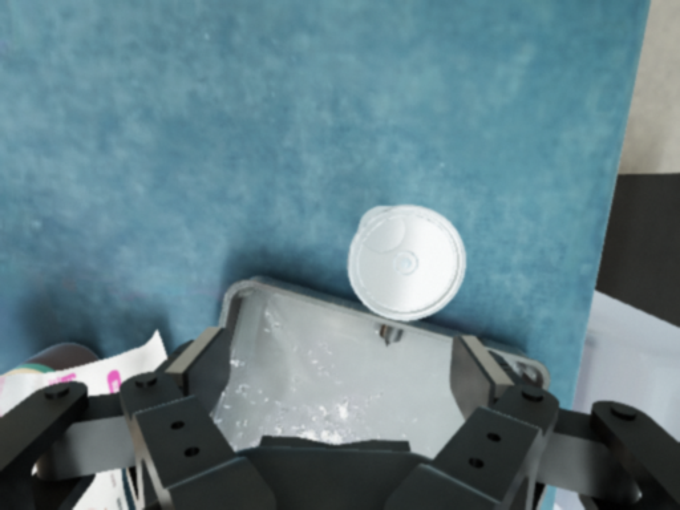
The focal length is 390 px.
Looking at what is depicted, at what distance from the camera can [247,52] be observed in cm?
31.7

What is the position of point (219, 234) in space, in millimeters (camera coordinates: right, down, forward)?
(-106, -18, 345)

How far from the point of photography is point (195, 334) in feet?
1.191

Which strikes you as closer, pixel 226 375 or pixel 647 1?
pixel 226 375

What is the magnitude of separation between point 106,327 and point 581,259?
43.1cm

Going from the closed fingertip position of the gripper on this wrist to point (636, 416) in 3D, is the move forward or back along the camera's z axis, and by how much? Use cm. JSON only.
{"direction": "back", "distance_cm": 5.8}

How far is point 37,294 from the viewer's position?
35.9 centimetres

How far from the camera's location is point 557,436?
0.092 m

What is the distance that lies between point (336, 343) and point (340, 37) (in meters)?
0.257

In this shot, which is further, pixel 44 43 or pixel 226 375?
pixel 44 43

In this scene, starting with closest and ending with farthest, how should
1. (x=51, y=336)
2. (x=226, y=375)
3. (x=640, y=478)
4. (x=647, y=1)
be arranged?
1. (x=640, y=478)
2. (x=226, y=375)
3. (x=647, y=1)
4. (x=51, y=336)

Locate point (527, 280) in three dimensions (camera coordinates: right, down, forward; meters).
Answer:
(0.166, 0.023, 0.347)

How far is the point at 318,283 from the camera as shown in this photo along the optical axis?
35.2cm

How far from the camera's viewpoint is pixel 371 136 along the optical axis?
32.7 cm

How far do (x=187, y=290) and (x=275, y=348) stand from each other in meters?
0.095

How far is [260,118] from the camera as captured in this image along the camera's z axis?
0.326 metres

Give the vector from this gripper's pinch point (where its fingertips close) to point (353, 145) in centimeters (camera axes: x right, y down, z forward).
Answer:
(1.1, -12.8, 18.0)

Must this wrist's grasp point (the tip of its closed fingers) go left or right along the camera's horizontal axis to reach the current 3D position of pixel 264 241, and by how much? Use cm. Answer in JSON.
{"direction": "left", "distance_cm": 6.6}

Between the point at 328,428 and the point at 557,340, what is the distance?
22.6 centimetres

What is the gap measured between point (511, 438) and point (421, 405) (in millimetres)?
315

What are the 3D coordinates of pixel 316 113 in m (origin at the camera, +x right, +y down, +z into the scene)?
(-0.019, -0.117, 0.325)

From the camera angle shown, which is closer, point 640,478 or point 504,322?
point 640,478

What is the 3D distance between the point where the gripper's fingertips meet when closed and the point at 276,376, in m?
0.235

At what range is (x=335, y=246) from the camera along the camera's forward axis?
0.345 metres

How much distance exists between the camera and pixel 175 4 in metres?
0.312

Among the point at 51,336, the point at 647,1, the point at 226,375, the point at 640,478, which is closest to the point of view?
the point at 640,478

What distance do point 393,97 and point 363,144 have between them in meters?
0.044
